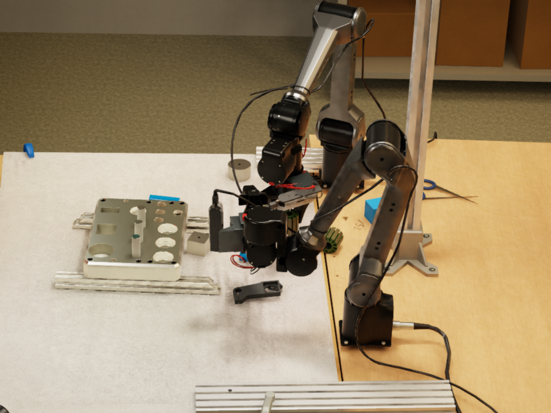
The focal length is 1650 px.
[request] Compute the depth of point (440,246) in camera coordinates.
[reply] ~3.40 meters.
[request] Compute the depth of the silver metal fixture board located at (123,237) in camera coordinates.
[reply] ~3.26 meters.
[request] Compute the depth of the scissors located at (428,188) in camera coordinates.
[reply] ~3.59 meters.
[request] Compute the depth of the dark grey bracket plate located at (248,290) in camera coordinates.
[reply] ~3.20 meters.
